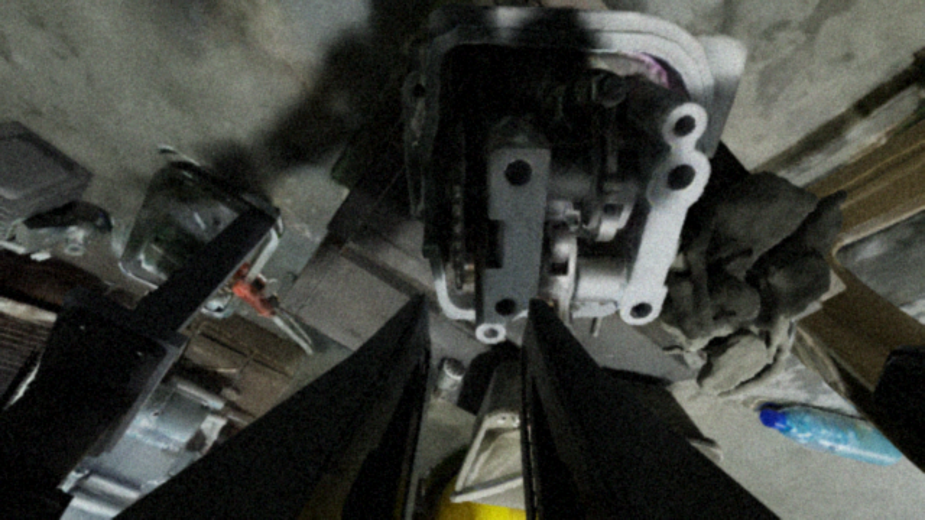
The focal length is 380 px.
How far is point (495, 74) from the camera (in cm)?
14.9
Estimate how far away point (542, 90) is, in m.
0.151
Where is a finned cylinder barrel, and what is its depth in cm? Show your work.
Location: (42, 218)
Edges: (50, 143), (50, 256)
Size in the image = 256 − 143 = 113 px
Actual size ≈ 16.8 cm
Depth = focal length × actual size / size in the image = 380 × 16.8 / 113 = 56.5 cm
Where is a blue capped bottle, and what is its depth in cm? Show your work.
Location: (817, 432)
Edges: (826, 453), (836, 414)
Size in the image = √((836 − 826)² + (453 − 414)²) = 40 px
Actual size ≈ 8.3 cm
Depth = focal length × actual size / size in the image = 380 × 8.3 / 40 = 78.9 cm
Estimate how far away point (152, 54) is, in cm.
49.1
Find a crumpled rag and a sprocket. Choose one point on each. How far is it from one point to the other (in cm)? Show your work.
Crumpled rag: at (773, 243), depth ≈ 21.4 cm
Sprocket: at (457, 207), depth ≈ 12.9 cm
Gap across the image ≈ 17.7 cm
Depth gap = 21.4 − 12.9 = 8.5 cm
Straight-line distance = √(gap across the image² + depth gap²) = √(17.7² + 8.5²) = 19.6 cm
